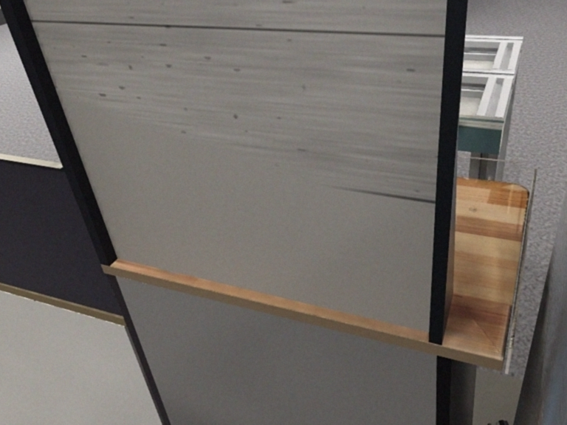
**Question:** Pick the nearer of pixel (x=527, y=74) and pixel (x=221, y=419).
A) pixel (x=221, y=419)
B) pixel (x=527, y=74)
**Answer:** A

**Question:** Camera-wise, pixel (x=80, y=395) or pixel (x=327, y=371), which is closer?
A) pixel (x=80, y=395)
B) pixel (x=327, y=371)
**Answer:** B

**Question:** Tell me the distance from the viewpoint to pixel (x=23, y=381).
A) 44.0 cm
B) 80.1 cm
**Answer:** B

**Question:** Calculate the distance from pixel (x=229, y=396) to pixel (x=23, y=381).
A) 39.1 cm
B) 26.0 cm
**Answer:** A

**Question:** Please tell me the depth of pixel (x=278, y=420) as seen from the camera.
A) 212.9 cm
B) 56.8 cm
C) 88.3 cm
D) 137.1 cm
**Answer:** B

